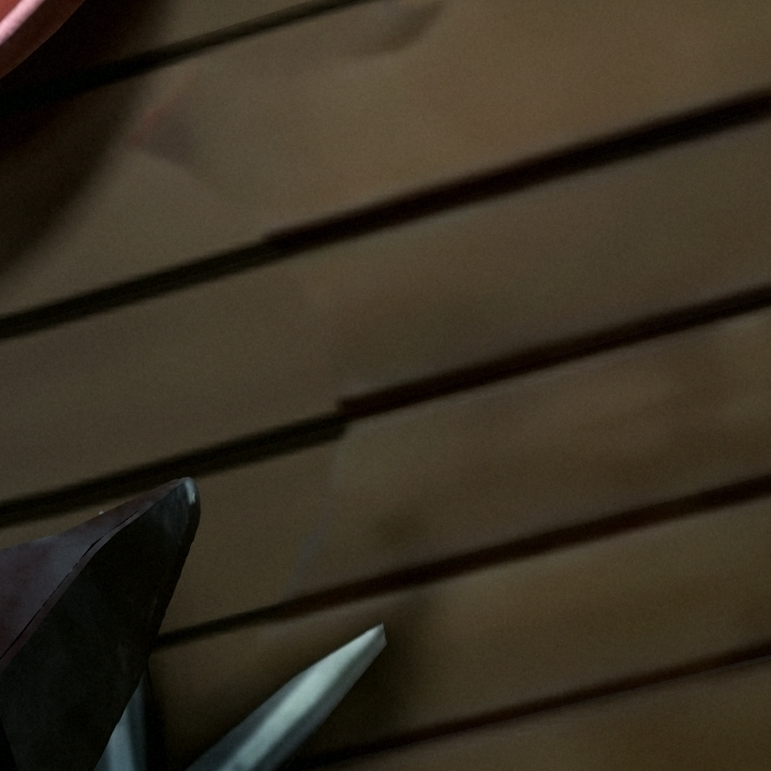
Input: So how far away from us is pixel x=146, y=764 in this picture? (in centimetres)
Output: 27.7 cm.
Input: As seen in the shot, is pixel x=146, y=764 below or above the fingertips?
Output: Below.
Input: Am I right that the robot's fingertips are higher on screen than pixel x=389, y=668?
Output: Yes.
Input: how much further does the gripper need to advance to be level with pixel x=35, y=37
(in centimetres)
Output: 6.7 cm.
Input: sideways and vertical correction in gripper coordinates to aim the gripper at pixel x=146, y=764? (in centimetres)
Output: Left by 10.7 cm, then down by 15.2 cm.
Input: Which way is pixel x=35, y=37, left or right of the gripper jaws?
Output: Left.
